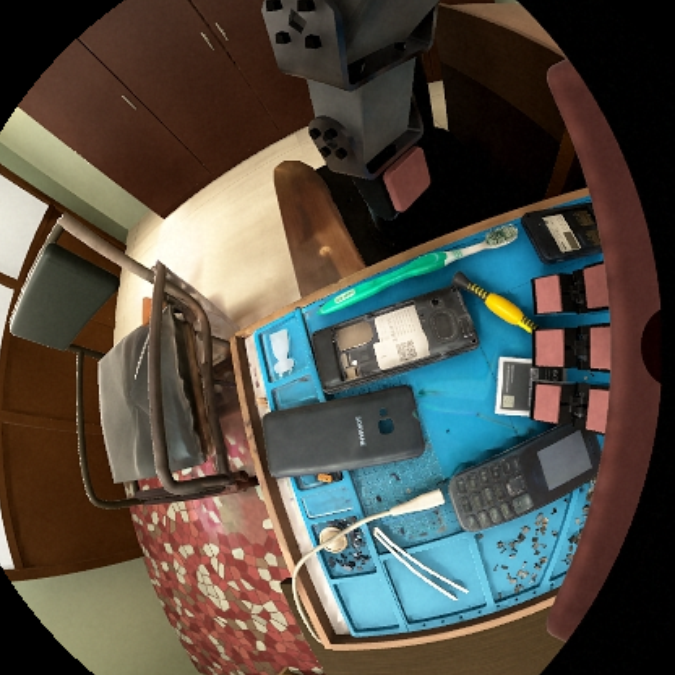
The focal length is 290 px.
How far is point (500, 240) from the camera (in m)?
0.209
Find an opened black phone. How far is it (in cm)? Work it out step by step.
Position in the image: (416, 326)
Edges: (316, 366), (470, 314)
Size in pixels = sqrt((470 - 316)^2 + (366 - 314)^2) = 163 px
True size: about 12.1 cm
Depth = focal length * true size / size in pixels = 290 * 12.1 / 163 = 21.5 cm
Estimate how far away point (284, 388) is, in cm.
23.9
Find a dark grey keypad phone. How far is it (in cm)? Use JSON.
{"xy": [554, 460], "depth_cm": 15.7}
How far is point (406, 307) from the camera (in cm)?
22.0
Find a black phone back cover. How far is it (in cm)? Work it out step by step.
Position in the image: (354, 429)
Edges: (335, 399), (349, 470)
Size in pixels = sqrt((349 - 335)^2 + (470 - 399)^2) = 72 px
True size: about 5.4 cm
Depth = focal length * true size / size in pixels = 290 * 5.4 / 72 = 21.8 cm
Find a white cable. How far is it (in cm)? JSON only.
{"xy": [421, 502], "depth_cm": 17.8}
